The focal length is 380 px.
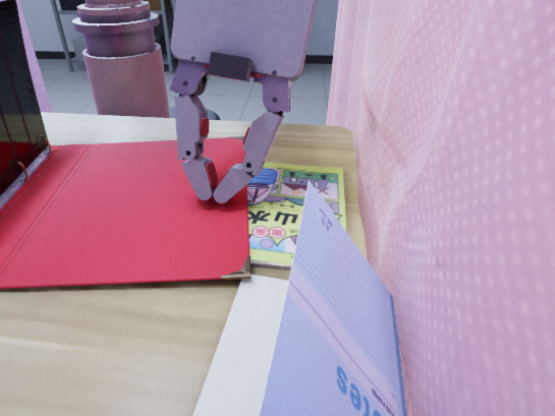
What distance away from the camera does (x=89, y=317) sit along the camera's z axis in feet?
1.097

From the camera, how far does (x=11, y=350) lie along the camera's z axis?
11.99 inches

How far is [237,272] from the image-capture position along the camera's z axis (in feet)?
1.218

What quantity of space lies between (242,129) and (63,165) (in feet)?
0.974

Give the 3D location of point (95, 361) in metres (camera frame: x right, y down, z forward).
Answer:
(-0.146, 0.123, 0.301)

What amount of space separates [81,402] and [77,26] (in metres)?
0.665

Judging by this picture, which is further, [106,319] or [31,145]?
[31,145]

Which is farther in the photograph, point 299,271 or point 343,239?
point 343,239

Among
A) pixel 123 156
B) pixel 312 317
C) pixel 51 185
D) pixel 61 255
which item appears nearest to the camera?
pixel 312 317

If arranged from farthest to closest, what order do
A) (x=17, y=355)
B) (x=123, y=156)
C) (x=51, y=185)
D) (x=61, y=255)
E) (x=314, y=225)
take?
(x=123, y=156) → (x=51, y=185) → (x=61, y=255) → (x=17, y=355) → (x=314, y=225)

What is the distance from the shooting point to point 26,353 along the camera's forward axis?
11.94 inches

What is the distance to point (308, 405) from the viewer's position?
181 mm

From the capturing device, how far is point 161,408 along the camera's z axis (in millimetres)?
275

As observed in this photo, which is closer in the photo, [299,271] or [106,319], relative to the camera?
[299,271]

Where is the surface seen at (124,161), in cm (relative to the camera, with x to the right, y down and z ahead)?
(-23.0, -7.0, 55.8)

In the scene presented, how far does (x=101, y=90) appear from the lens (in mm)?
738

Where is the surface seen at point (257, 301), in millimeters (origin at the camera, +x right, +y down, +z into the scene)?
(-19, 85, 353)

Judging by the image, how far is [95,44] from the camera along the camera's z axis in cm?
69.5

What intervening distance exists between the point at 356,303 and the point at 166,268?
0.191 m

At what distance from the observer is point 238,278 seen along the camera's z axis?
1.204ft

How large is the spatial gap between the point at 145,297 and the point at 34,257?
0.136m

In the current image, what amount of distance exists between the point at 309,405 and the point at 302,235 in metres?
0.102

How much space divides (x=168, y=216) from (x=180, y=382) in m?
0.206
